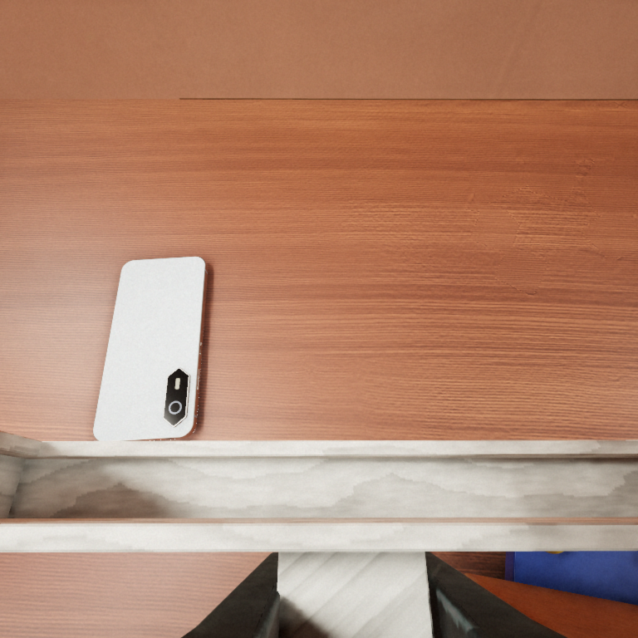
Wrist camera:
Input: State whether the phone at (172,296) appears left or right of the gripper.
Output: Left
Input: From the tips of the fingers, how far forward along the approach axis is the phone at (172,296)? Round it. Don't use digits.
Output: Twenty-three centimetres
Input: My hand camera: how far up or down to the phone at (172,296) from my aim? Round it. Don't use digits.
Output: Six centimetres up
